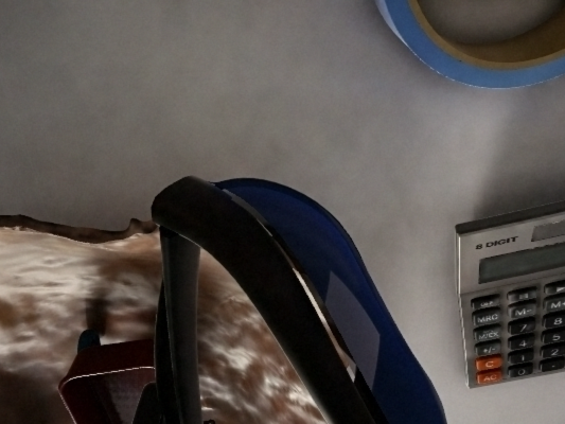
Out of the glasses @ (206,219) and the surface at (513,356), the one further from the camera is the surface at (513,356).
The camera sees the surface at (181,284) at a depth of 7.5 centimeters.
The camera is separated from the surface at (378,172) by 20.3 centimeters.
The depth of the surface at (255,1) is 16.3 centimeters.
